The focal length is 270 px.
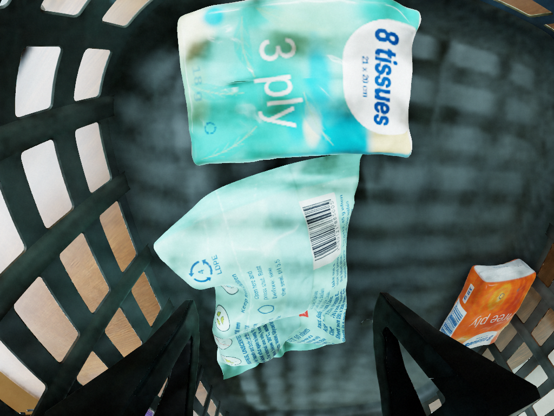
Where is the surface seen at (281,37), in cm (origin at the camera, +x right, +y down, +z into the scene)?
(0.1, -4.7, 6.4)

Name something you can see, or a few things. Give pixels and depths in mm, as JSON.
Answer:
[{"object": "orange tissue pack", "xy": [471, 326], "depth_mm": 133}]

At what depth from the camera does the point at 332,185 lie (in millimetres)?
104

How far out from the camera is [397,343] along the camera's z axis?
9.7cm

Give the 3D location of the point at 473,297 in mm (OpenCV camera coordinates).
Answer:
(116, 53, 126)

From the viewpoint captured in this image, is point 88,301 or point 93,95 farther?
point 88,301

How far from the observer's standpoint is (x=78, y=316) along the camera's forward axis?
0.07 m

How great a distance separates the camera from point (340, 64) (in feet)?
0.22

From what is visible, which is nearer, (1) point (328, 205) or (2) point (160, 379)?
(2) point (160, 379)

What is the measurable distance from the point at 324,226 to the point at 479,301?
0.371ft

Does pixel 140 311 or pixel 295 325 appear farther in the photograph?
pixel 295 325

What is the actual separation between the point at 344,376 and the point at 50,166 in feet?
0.91

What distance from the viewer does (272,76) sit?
7.0 cm

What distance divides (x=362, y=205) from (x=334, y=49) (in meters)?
0.07

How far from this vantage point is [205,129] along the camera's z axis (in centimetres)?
7.6

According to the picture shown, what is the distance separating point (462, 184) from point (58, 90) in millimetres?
163

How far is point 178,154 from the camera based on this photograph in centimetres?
10.6

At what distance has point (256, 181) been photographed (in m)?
0.10
